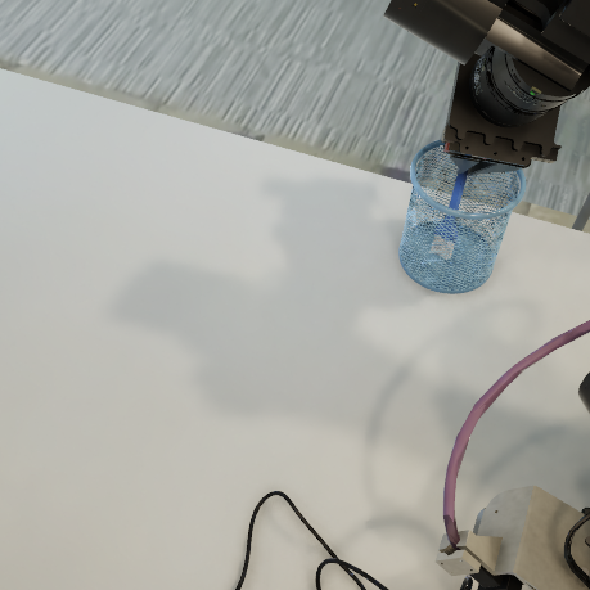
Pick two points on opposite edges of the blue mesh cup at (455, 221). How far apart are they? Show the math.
Actual size: about 7.8 cm
Opposite edges: (408, 205), (502, 238)
Size in the image = sqrt((502 - 408)^2 + (238 - 205)^2) = 100 px
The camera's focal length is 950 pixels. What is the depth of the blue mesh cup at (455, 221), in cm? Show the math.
Distance from the camera = focal length * actual size / size in the image = 950 * 7.8 / 100 = 74.1 cm
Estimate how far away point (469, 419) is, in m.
0.54
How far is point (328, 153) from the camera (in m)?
2.46
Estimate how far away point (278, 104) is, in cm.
257.5
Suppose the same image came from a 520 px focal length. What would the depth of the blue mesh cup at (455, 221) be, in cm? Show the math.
Distance from the camera = focal length * actual size / size in the image = 520 * 7.8 / 100 = 40.6 cm
